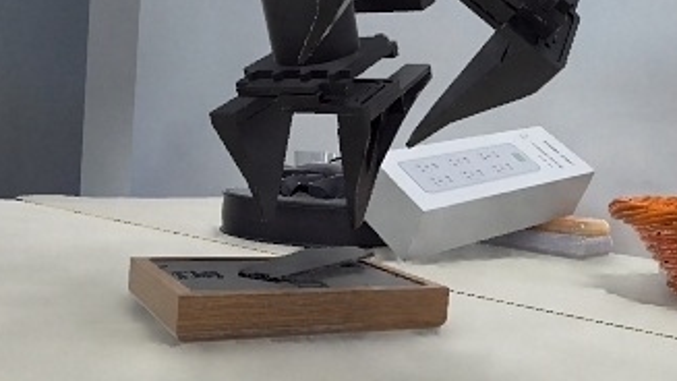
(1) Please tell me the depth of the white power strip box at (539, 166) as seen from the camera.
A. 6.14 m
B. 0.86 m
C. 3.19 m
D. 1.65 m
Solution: B
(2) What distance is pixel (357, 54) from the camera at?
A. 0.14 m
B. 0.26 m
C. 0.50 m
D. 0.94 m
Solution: C
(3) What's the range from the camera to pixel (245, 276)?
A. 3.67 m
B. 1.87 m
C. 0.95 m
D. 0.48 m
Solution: D
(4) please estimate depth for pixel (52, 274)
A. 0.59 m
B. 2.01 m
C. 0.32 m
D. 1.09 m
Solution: A
